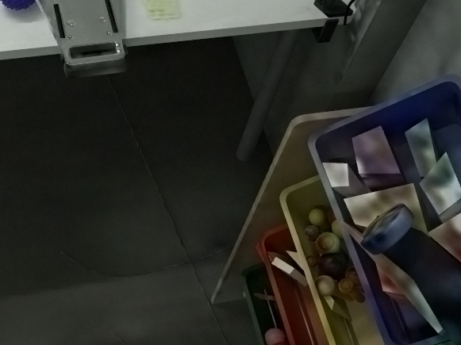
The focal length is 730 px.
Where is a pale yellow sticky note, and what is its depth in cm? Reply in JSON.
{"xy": [153, 1], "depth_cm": 161.4}
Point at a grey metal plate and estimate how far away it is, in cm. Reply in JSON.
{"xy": [94, 40], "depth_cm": 151.3}
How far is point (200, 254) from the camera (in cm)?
208.7
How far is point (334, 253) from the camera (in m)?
1.391
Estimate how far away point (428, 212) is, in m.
1.284
